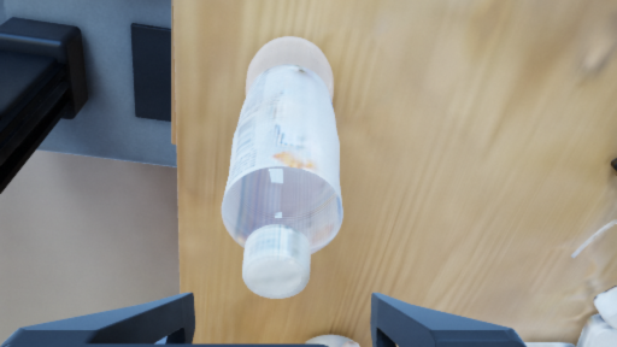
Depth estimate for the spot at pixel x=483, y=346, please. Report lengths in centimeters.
roughly 10.1 cm
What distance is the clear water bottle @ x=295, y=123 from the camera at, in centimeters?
roughly 25.9 cm
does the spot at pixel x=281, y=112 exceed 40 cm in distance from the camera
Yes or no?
no
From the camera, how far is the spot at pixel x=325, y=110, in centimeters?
roughly 29.1 cm
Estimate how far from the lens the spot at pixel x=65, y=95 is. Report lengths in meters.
roughly 0.919 m
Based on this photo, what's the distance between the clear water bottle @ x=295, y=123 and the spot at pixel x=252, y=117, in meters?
roughly 0.027 m
